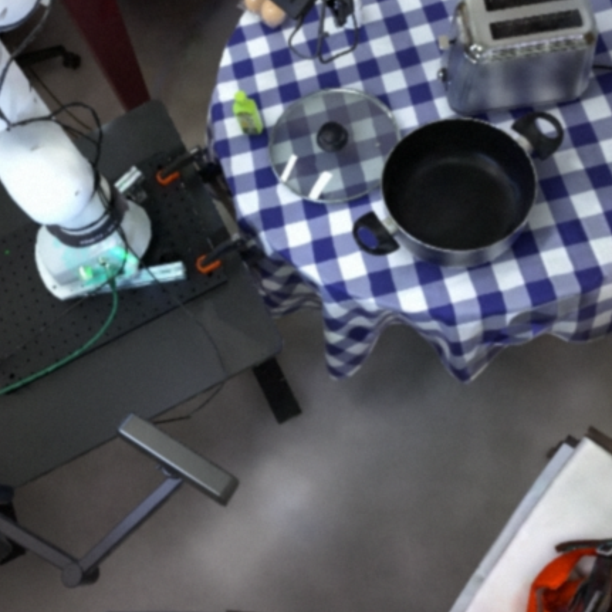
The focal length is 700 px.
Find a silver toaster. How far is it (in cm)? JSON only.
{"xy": [484, 56], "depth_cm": 113.2}
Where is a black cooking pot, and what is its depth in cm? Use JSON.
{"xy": [486, 196], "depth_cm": 122.6}
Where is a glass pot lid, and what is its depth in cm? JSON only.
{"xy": [313, 132], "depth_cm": 131.6}
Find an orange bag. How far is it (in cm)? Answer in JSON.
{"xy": [570, 604], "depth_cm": 109.2}
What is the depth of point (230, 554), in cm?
179.2
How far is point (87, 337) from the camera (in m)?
1.271
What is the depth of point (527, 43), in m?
1.117
